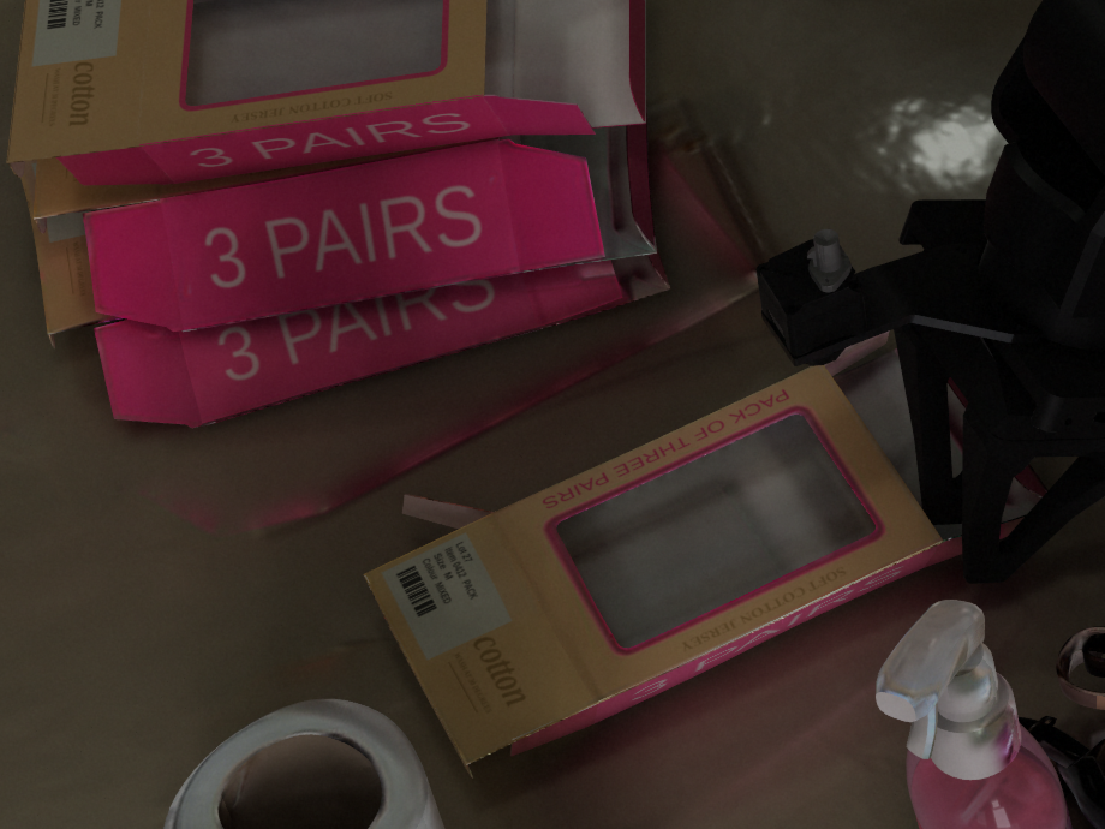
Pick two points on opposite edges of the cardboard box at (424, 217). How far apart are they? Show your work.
Real span ~ 19.7 cm
Edge pixels: (87, 247), (650, 198)
Span in the image = sqrt((650 - 87)**2 + (247 - 198)**2) = 565 px
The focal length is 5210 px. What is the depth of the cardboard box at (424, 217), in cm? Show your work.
Distance from the camera = focal length * real span / span in the image = 5210 * 19.7 / 565 = 181.7 cm
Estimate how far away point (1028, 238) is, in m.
1.57
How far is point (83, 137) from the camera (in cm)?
177.2
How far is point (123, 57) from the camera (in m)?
1.79
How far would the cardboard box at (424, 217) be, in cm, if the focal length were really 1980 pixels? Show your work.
Distance from the camera = focal length * real span / span in the image = 1980 * 19.7 / 565 = 69.0 cm
